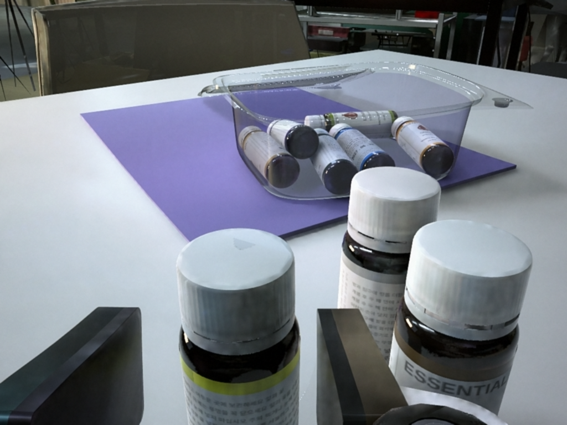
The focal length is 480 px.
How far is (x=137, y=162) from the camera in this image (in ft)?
1.227

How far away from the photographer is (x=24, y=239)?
27.3 cm

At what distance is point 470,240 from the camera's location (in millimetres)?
90

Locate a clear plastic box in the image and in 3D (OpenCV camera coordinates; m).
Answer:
(299, 172), at (0.010, -0.024, 0.295)

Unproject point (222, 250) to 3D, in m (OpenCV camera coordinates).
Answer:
(-0.011, 0.007, 0.087)

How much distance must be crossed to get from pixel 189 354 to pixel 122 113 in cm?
45.6

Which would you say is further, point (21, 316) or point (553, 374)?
point (21, 316)

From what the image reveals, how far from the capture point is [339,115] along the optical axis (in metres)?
0.401

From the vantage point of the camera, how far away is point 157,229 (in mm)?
283

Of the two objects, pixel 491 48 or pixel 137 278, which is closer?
pixel 137 278

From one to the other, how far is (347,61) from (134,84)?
1.149ft

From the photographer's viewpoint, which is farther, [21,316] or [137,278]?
[137,278]

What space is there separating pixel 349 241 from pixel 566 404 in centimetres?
11.5

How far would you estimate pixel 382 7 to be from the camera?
158.9 cm

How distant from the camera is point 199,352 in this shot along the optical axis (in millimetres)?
85

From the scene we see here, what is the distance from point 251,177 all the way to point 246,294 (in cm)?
27.4

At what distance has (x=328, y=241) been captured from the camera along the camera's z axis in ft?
0.892

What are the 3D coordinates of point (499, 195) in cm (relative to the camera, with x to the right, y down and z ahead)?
(14.8, -1.2, 32.8)
